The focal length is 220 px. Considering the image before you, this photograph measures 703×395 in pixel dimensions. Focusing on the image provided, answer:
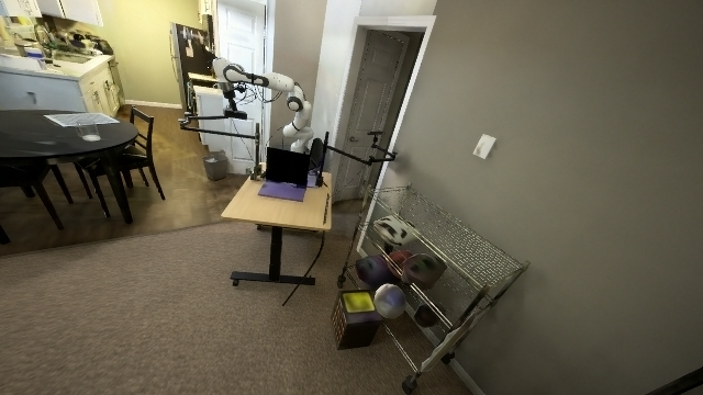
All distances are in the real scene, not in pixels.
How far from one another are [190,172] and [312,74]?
2.109 metres

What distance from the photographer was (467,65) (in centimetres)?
132.3

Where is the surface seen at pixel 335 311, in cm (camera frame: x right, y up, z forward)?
(-11.6, -83.1, 164.0)

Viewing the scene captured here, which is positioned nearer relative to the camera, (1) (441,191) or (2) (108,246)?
(1) (441,191)

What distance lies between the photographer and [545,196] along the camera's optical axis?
1.101m

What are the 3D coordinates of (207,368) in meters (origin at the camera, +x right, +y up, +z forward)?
(-0.857, -1.013, 1.332)

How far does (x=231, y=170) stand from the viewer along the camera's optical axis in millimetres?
3208

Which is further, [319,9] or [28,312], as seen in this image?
[319,9]

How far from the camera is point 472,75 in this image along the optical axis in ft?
4.281

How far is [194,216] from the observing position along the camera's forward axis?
7.804ft

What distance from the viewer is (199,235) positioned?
2171mm

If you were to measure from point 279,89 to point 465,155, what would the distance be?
4.239ft

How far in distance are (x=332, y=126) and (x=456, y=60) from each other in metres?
1.511

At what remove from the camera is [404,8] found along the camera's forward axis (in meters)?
1.632

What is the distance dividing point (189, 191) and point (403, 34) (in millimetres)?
3039

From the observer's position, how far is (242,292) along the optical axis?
1778 millimetres

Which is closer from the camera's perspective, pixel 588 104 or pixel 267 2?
pixel 588 104
